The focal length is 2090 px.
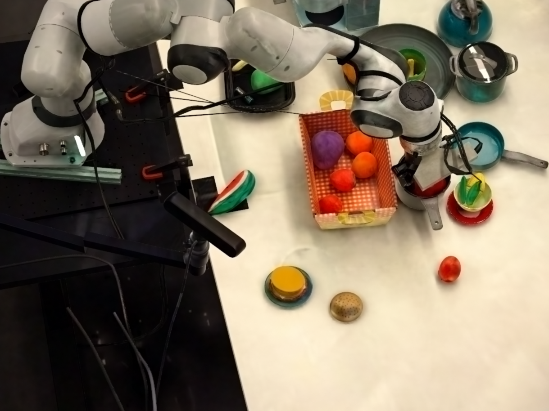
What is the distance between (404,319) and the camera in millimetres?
4333

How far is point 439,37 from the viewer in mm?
4658

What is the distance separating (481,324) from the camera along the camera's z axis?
4.323m

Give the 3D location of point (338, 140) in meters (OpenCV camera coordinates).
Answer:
(0.136, -0.141, 4.486)

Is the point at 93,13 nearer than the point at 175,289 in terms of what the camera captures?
Yes

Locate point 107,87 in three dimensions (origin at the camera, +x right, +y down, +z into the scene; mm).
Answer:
(-370, -262, 4633)

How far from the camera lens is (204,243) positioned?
3.942m

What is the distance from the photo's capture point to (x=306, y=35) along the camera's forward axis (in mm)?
4076

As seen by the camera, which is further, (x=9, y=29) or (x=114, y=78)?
(x=9, y=29)

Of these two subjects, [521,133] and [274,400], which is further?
[521,133]

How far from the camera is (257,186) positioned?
14.781 feet

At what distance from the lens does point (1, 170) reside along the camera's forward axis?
177.18 inches

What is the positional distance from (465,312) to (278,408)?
1.466ft

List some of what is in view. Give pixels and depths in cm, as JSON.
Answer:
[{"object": "dark lid", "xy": [477, 66], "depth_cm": 455.0}, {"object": "teal pot", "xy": [494, 88], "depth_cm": 456.1}, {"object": "yellow burger slice", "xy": [291, 279], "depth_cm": 433.2}, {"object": "tan toy food", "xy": [341, 305], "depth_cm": 432.7}]

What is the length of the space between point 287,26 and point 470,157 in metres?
0.490

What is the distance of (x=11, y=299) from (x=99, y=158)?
83.1 centimetres

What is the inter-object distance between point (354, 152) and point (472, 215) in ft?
0.950

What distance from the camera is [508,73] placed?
455.5 centimetres
